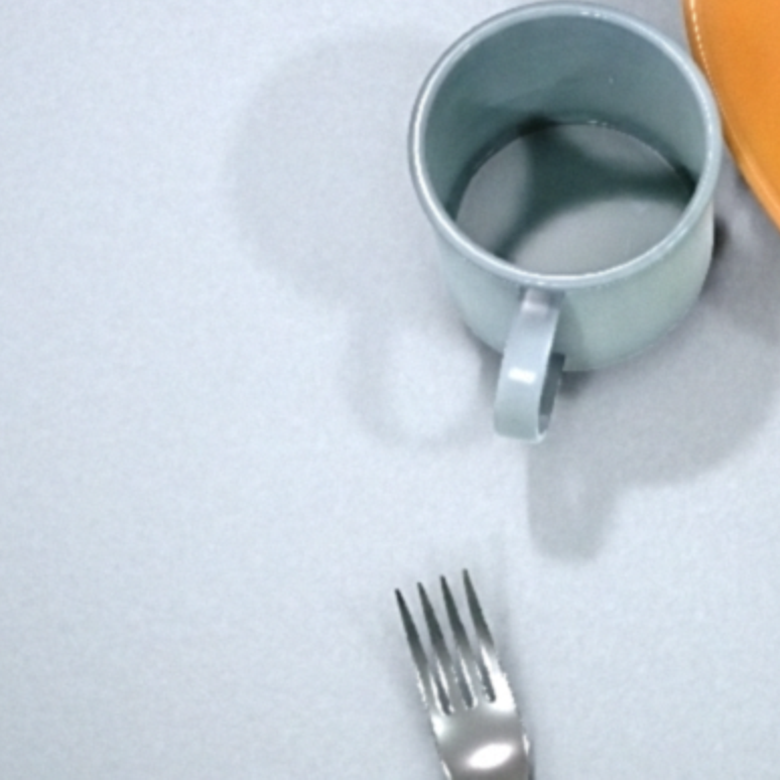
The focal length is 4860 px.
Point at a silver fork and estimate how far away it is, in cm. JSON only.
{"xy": [458, 734], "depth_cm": 139.0}
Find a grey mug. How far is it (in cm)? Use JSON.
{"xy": [613, 202], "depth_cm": 144.7}
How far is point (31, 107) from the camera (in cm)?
146.3
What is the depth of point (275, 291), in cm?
144.2
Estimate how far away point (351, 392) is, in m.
1.431
